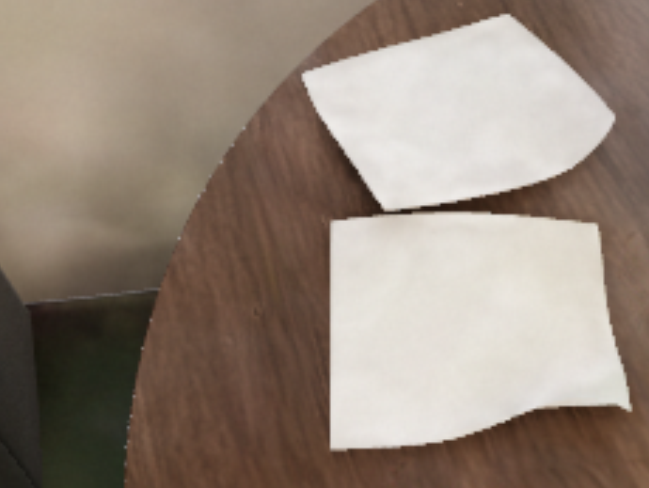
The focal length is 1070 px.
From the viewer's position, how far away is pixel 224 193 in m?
0.526

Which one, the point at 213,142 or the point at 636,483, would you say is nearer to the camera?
the point at 636,483

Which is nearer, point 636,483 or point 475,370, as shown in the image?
point 636,483

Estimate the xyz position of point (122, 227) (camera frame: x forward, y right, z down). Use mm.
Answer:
(1400, -261, -21)

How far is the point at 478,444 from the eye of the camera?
1.397ft

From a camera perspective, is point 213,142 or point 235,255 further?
point 213,142

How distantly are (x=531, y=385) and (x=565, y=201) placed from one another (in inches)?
4.20

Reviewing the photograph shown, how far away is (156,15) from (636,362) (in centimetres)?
82.9

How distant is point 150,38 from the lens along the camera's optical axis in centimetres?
117.6

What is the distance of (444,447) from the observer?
16.78 inches

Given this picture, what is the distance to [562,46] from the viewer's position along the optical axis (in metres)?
0.576

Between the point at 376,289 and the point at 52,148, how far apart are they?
883 mm

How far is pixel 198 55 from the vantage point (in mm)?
1202

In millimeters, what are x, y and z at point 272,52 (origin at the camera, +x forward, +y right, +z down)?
(1211, -58, -215)

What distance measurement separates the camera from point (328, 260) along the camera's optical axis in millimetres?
493

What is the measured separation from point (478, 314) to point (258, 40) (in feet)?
2.585

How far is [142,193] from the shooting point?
1.357 meters
